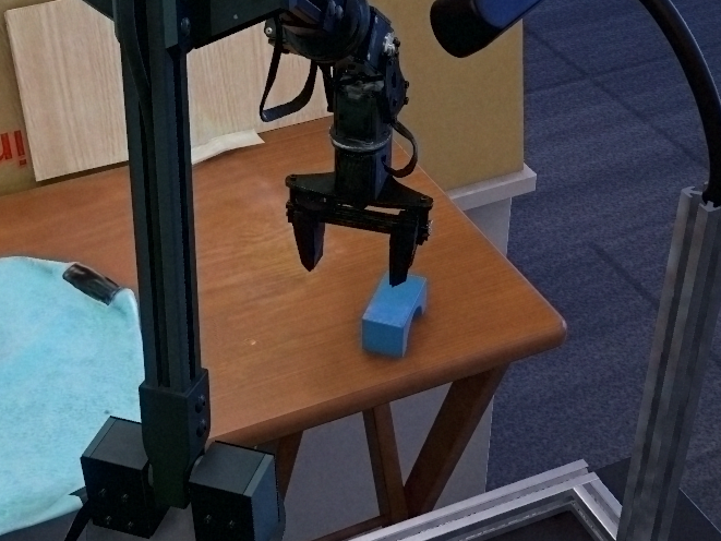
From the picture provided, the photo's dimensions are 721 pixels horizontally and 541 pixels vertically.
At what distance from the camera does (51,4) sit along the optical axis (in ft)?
3.25

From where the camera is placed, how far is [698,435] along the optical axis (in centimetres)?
180.4

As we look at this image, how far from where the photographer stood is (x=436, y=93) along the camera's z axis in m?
1.20

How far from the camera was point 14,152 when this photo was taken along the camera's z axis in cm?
103.9

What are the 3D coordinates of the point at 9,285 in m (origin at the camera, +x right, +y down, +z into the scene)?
(-0.265, 0.011, 0.943)

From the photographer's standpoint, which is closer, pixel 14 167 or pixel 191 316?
pixel 191 316

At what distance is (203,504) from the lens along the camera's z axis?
1.943 feet

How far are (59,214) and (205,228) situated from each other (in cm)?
12.3

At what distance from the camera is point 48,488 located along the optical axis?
2.554 ft

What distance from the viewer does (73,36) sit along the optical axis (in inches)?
39.80

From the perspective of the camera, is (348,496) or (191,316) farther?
(348,496)

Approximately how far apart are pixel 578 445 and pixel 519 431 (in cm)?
8.5

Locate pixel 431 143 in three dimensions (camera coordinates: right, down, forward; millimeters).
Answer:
(69, -123, 1218)

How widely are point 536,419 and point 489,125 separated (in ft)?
2.31

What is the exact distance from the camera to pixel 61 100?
103.0cm

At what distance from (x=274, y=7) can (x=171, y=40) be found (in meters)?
0.04
